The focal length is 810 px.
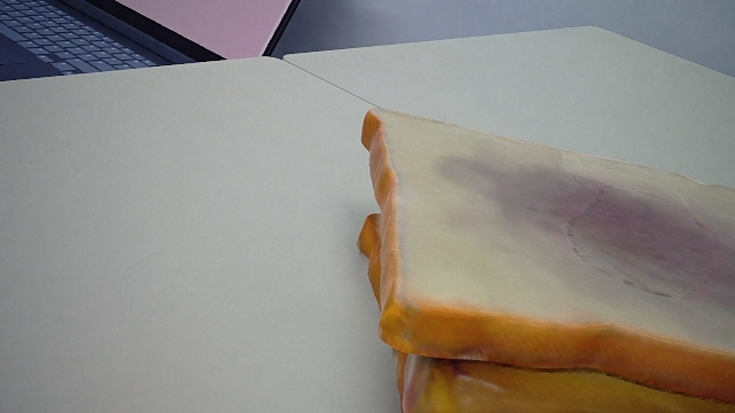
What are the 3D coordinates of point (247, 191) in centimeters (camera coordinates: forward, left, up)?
(26.1, 3.9, 0.5)

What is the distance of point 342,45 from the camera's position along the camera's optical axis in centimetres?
91.0

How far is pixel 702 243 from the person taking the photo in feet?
0.68

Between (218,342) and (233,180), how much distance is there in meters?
0.09

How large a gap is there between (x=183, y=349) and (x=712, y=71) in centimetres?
58.7

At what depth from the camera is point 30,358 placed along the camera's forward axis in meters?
0.17

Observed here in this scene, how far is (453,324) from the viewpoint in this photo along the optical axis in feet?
0.48

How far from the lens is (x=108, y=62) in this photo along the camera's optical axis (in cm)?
77.5

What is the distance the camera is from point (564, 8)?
74.0cm

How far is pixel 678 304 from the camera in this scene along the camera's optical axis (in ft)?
0.56

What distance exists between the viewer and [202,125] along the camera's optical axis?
0.30m

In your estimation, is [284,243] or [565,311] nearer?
[565,311]

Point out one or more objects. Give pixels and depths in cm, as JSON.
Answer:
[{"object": "bread slice", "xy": [512, 207], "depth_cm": 19.8}]

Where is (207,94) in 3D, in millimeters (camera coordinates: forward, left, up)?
(329, 65, 46)

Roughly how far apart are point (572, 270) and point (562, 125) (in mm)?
253

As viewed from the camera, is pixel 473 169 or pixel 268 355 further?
pixel 473 169

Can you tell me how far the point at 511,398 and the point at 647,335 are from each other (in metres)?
0.03

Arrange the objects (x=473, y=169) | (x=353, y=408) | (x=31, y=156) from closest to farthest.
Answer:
1. (x=353, y=408)
2. (x=473, y=169)
3. (x=31, y=156)
